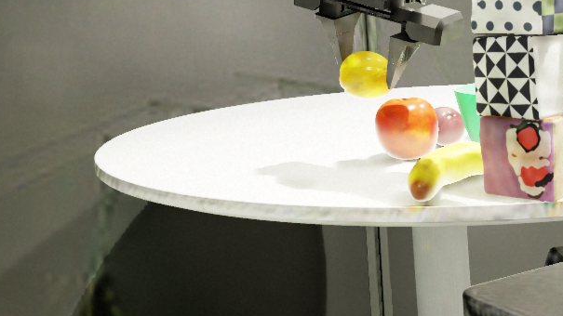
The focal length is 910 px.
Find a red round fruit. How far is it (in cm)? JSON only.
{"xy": [406, 135], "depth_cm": 108.9}
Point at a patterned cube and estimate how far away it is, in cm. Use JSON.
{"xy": [512, 68], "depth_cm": 86.7}
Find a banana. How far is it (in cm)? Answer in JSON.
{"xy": [449, 163], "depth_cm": 94.1}
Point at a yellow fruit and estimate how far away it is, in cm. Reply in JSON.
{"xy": [356, 79], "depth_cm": 101.5}
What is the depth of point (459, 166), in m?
0.95
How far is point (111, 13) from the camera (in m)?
1.72
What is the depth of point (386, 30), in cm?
201.0
